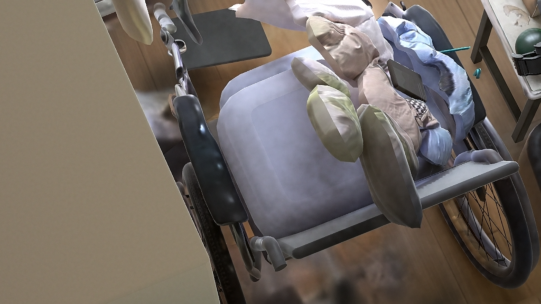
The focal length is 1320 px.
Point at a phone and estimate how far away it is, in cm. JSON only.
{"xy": [405, 82], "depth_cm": 234.8}
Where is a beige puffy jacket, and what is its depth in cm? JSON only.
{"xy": [338, 43], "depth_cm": 225.3}
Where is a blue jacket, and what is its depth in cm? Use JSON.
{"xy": [445, 69], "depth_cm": 240.1}
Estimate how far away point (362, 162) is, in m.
2.134
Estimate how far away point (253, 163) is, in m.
2.325
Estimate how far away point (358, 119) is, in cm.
211.9
